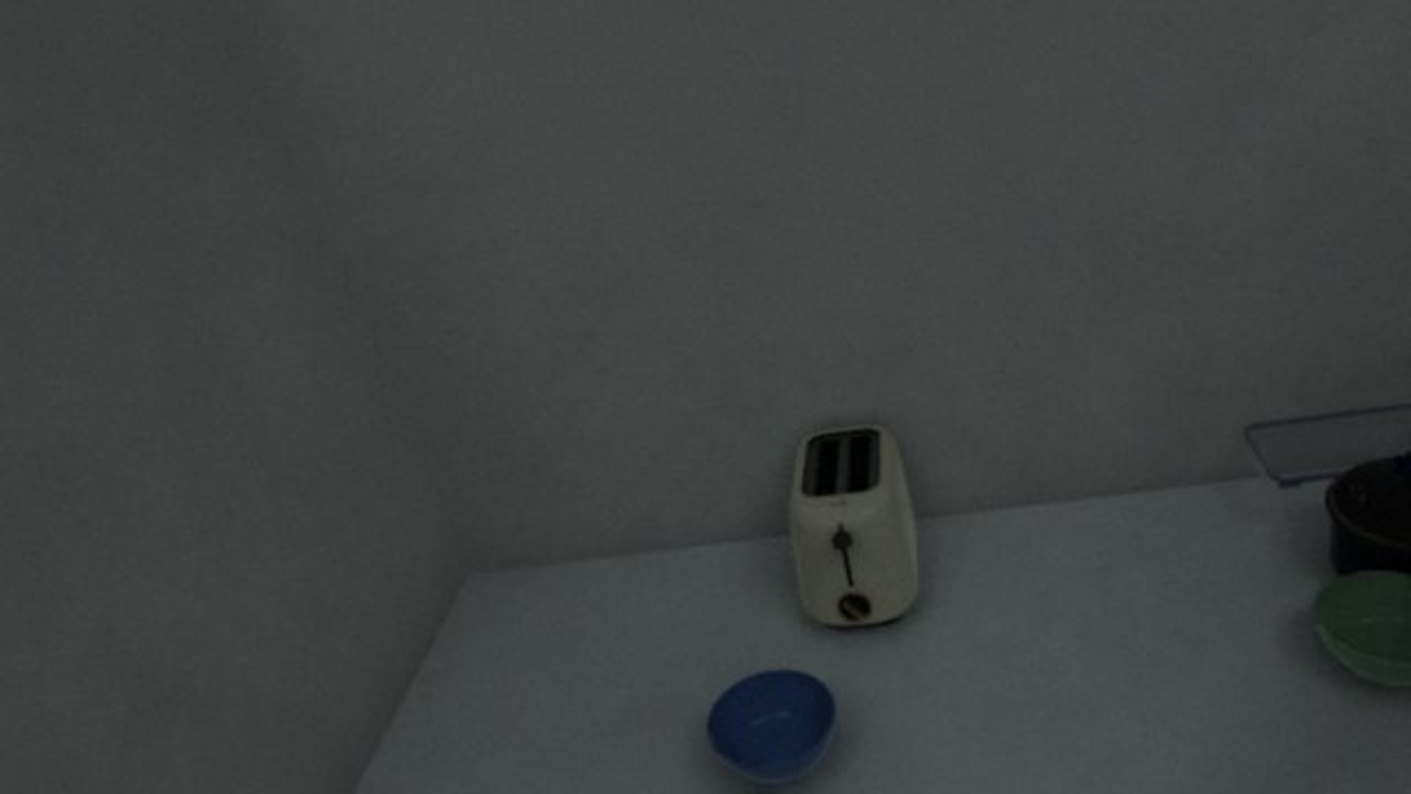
To fit around the blue bowl seen at <783, 731>, the fingers should spread 12.3cm.
The true length of the cream toaster seen at <834, 523>, not its pixel size, is 24.6cm.
The distance separating the cream toaster seen at <834, 523> and the dark blue saucepan seen at <1343, 548> is roughly 50.4cm.
